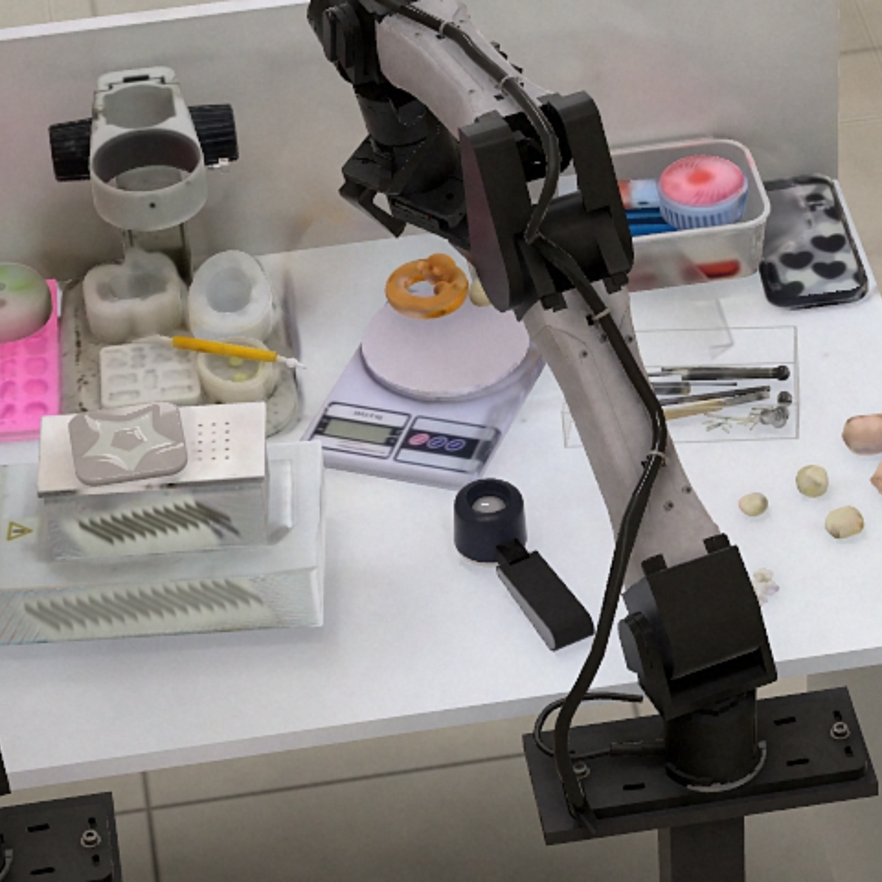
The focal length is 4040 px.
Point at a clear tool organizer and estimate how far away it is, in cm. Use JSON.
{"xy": [763, 351], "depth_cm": 302.0}
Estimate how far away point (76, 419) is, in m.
2.78
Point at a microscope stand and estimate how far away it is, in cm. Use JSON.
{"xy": [153, 219], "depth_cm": 289.4}
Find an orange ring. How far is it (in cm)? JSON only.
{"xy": [441, 276], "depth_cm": 305.4}
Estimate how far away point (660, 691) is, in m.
2.60
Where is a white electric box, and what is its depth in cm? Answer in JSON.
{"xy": [204, 533], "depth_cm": 277.3}
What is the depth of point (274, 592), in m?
2.77
